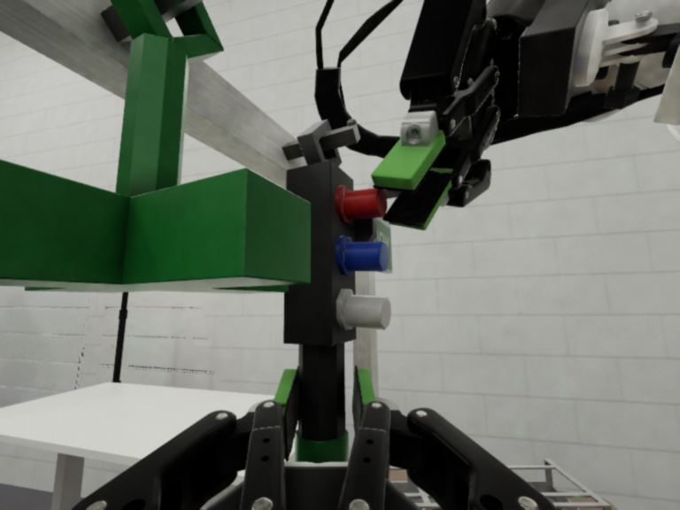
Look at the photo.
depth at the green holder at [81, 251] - 6.5 cm
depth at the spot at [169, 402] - 133.1 cm
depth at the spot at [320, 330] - 16.0 cm
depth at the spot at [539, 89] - 19.2 cm
